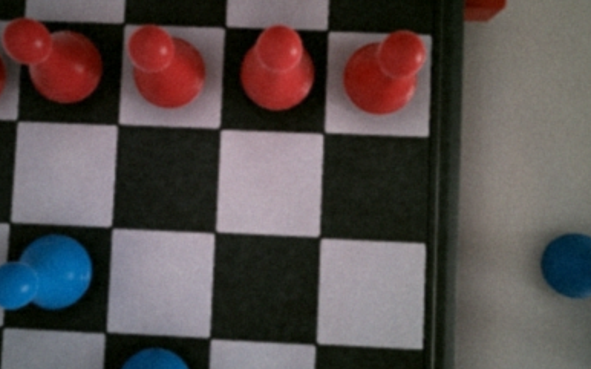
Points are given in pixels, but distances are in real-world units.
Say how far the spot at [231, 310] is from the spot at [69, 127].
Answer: 5.1 centimeters.
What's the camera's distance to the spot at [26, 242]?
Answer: 10.1 centimeters.
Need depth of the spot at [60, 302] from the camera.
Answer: 9.7 centimeters.
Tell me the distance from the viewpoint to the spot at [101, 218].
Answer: 10.2 centimeters.
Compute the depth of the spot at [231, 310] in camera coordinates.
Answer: 10.3 centimeters.
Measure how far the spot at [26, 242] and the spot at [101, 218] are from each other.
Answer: 1.7 centimeters.
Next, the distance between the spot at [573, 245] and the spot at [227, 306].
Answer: 7.9 centimeters.
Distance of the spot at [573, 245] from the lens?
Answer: 11.9 centimeters.
